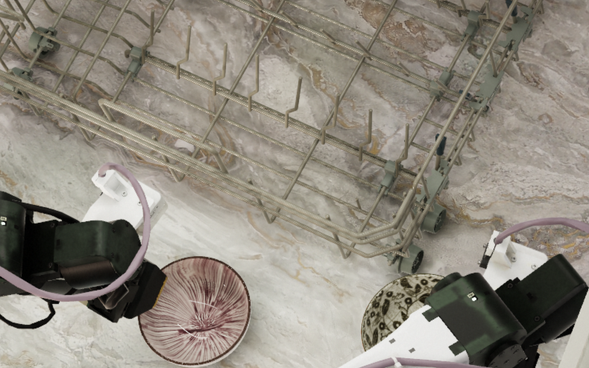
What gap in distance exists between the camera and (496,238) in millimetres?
2408

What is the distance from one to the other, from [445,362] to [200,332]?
0.520m

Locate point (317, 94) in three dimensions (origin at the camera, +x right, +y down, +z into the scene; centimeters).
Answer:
(2.4, -9.3, 277.8)

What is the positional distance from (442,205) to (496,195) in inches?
2.21

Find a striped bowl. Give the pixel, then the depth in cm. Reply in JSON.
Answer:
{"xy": [211, 323], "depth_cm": 268.9}

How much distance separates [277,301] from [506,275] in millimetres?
350

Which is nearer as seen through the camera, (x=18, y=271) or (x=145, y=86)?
(x=18, y=271)

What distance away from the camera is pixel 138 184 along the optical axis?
8.110 ft

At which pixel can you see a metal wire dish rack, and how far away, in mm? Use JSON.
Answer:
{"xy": [434, 220], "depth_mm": 2672}

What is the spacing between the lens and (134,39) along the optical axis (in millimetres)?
2836

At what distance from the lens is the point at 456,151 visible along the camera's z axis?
8.676ft

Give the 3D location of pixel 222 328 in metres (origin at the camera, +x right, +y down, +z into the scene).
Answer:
(-0.072, 0.146, 2.683)

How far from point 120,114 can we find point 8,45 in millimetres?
139

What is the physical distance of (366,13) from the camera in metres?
2.803

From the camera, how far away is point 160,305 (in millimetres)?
2687

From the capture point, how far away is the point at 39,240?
245.8 centimetres

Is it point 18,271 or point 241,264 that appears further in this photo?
point 241,264

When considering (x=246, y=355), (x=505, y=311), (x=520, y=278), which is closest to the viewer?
(x=505, y=311)

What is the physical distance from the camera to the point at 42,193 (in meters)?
2.787
